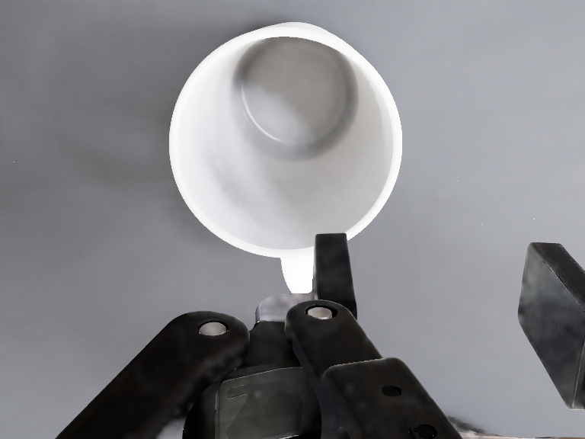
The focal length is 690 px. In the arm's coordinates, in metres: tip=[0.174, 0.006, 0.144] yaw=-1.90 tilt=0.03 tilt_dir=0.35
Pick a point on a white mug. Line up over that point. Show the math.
White mug: pixel (325, 126)
Where the gripper would land: (393, 174)
Error right in the picture ≈ -0.022 m
Error up in the picture ≈ -0.011 m, after correcting for the viewing angle (in raw pixels, the point is above the landing spot)
Picture right, in the arm's axes = (cos(yaw), sin(yaw)) = (cos(-1.90), sin(-1.90)) = (-0.323, -0.946)
Picture up, in the arm's axes = (-sin(yaw), cos(yaw)) = (0.946, -0.323)
Move = error right * picture right + error up * picture up = -0.022 * (-0.323, -0.946) + (-0.011) * (0.946, -0.323) = (-0.003, 0.024) m
Target = tip + move = (0.174, 0.006) + (-0.003, 0.024) = (0.171, 0.030) m
Distance to move = sqrt((-0.003)^2 + 0.024^2) = 0.024 m
Lined up before moving (within 0.02 m)? 0.024 >= 0.02, so no
